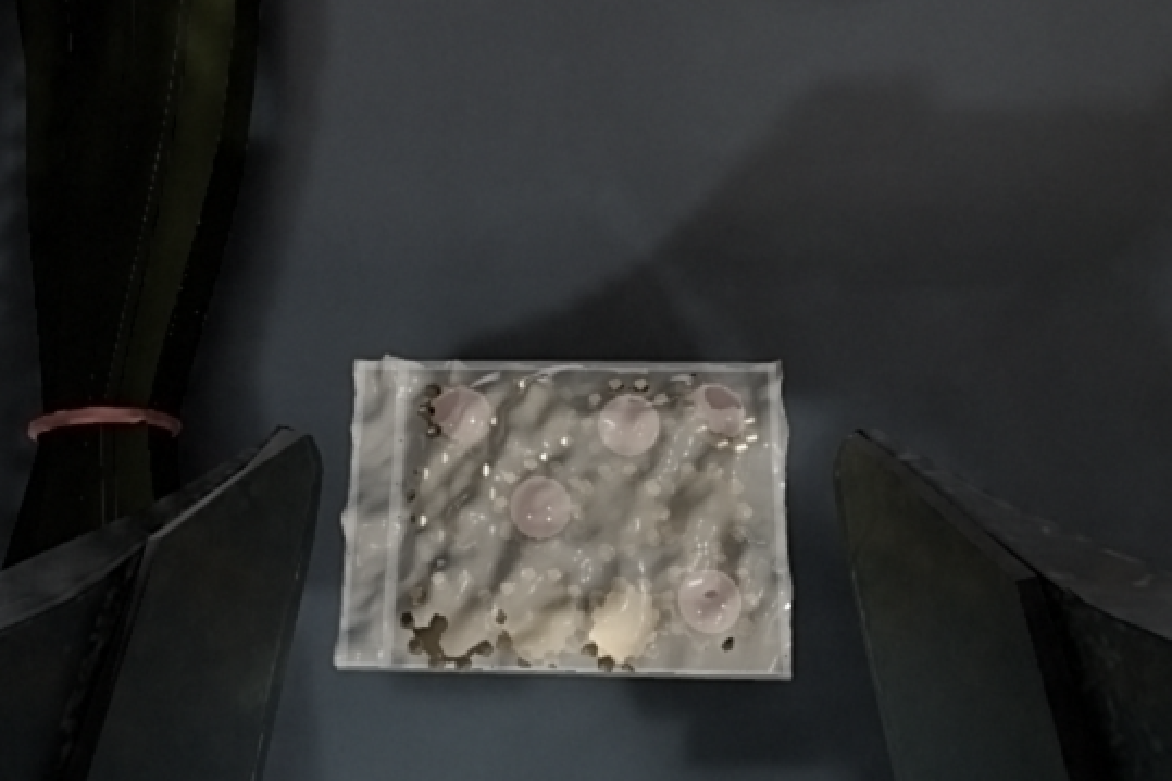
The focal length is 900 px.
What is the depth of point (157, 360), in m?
0.166
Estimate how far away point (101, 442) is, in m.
0.162
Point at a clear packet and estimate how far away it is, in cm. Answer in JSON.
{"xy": [603, 564], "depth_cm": 15.7}
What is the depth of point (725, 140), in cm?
19.0
